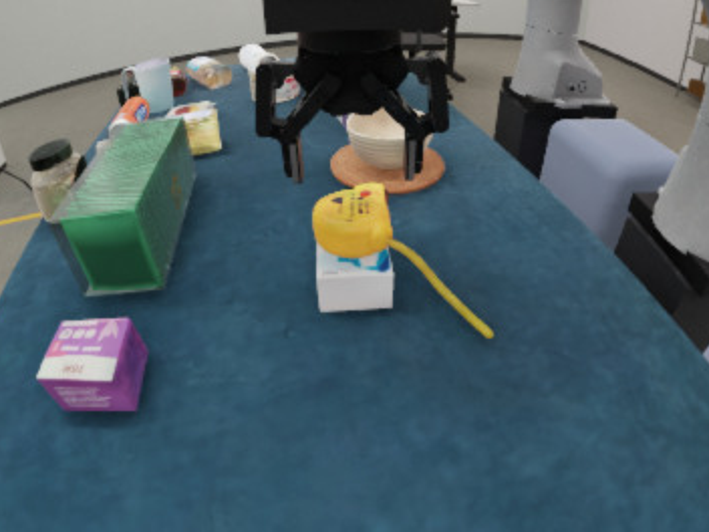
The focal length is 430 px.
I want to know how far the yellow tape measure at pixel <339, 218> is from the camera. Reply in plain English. The yellow tape measure at pixel <339, 218> sits 35.0 centimeters from the camera.
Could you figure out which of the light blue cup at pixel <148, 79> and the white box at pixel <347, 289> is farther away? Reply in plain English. Out of the light blue cup at pixel <148, 79> and the white box at pixel <347, 289>, the one further from the camera is the light blue cup.
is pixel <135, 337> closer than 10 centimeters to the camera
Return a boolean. false
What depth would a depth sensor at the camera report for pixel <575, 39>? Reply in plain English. The distance between the lens and pixel <575, 39> is 67.4 centimeters.
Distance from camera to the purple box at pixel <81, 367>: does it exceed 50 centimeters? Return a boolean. false
